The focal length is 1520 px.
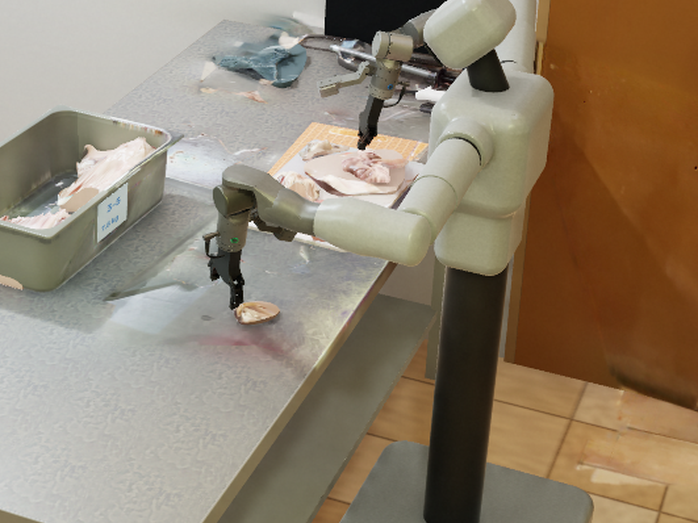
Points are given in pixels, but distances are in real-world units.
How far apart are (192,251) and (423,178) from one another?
0.662 meters

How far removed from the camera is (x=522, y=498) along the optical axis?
3.582 m

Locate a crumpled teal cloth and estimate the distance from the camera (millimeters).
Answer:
(288,68), 4017 millimeters

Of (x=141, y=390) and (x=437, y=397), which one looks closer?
(x=141, y=390)

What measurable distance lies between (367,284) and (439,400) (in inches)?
14.77

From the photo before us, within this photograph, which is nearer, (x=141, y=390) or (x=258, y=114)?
(x=141, y=390)

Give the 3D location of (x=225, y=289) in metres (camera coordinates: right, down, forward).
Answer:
(-0.247, 0.056, 3.039)

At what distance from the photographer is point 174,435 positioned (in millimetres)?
2618

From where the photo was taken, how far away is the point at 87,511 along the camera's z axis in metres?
2.434

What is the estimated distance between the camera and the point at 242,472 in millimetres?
2557

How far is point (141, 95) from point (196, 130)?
9.95 inches

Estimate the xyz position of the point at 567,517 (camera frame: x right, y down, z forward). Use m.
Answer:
(0.497, 0.582, 3.533)

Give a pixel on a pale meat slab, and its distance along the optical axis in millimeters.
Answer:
(331, 170), 3450 millimeters

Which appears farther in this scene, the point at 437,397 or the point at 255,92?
the point at 255,92

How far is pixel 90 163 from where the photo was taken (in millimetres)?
3368

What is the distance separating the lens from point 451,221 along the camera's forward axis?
3.052 meters

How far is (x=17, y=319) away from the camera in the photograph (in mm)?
2905

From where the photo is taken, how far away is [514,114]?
2881 millimetres

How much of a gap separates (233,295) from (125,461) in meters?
0.436
